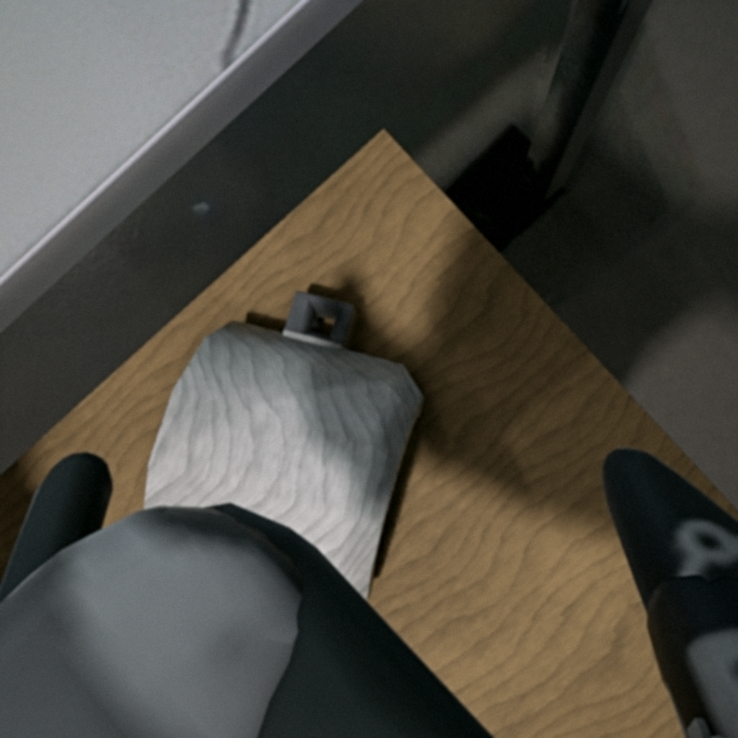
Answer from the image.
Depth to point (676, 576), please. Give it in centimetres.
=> 10.3
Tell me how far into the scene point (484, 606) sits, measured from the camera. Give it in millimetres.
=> 250
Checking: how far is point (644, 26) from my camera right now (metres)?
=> 0.920
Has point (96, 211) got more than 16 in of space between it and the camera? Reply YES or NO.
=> NO
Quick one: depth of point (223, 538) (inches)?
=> 1.6
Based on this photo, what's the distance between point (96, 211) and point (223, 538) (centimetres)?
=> 16.5
